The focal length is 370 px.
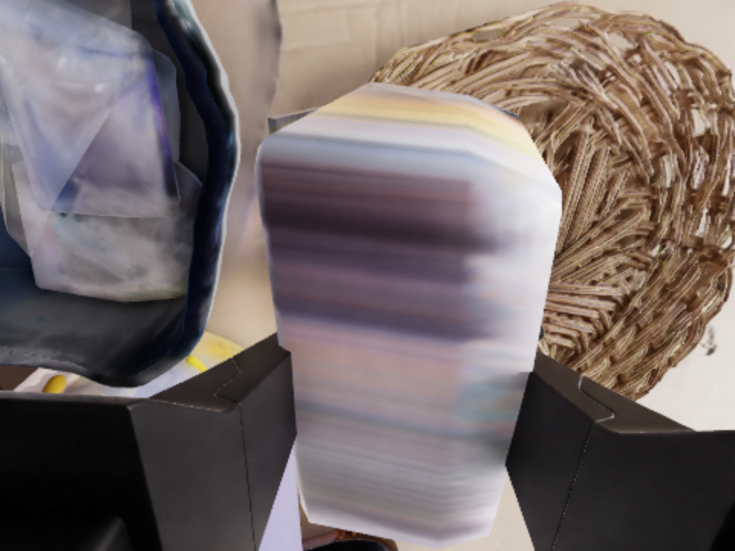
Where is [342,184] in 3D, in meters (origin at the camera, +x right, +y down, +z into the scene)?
(-0.004, -0.016, 0.065)

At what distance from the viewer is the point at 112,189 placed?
0.790 feet

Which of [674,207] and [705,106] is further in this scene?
[674,207]

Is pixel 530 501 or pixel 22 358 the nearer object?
pixel 530 501

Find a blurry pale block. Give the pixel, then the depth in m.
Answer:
(437, 227), 0.064 m

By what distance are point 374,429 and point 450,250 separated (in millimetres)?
47

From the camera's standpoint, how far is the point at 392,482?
91 millimetres

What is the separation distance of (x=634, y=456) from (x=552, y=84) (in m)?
0.29

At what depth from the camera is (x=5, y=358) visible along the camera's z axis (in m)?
0.23

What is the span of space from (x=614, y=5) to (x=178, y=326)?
39.8cm

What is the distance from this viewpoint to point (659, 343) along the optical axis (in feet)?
1.27

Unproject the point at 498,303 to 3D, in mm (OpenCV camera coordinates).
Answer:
(25, 5, 70)

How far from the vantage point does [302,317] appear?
0.254 feet

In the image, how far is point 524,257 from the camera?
6.6 cm

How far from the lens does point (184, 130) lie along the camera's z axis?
0.27 m

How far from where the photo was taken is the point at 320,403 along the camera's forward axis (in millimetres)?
86

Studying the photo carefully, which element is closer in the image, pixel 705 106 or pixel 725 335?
pixel 705 106

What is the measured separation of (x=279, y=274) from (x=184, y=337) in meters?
0.19
